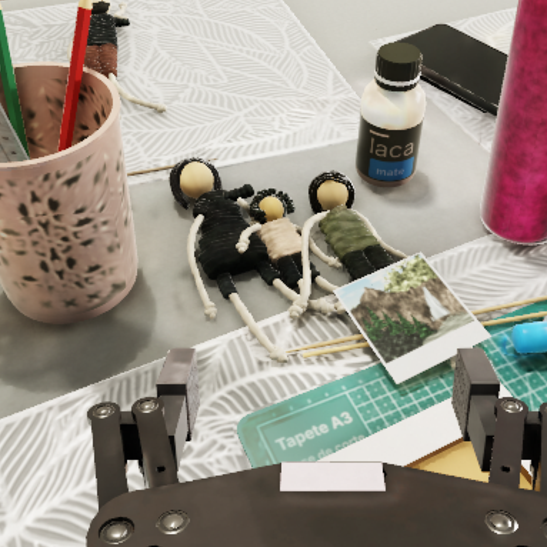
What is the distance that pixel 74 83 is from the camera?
1.218 ft

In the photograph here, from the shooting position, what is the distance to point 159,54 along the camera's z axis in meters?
0.62

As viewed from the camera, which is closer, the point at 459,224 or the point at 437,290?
the point at 437,290

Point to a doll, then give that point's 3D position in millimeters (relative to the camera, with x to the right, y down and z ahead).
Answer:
(227, 214), at (-29, -38, 454)

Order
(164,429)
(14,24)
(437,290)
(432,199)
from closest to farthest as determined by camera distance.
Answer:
(164,429)
(437,290)
(432,199)
(14,24)

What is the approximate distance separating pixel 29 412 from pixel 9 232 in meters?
0.09

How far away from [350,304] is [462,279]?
0.08 m

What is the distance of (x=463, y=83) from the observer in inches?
22.32

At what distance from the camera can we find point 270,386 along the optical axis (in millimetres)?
377

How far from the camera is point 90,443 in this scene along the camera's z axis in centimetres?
35.5

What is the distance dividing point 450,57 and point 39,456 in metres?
0.46

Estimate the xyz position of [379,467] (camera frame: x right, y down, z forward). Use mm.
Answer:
(21, 39, 142)

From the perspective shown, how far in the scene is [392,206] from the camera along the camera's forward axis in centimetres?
48.0

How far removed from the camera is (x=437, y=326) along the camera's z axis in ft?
1.27

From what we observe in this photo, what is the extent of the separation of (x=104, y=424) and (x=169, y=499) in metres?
0.03

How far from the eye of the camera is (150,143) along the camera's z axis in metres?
0.53

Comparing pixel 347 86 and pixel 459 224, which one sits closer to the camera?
pixel 459 224

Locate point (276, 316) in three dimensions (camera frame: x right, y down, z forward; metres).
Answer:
(0.002, 0.025, 0.411)
